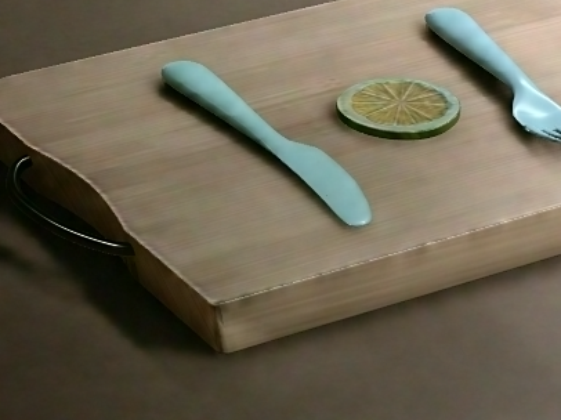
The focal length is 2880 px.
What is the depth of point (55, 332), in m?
1.15
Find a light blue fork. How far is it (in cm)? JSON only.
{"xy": [464, 28], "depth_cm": 134.8}
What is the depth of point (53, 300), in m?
1.17
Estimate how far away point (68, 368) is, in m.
1.12
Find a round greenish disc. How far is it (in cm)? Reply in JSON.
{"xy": [426, 105], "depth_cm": 128.2}
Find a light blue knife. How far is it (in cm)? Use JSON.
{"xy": [300, 155], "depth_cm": 123.3}
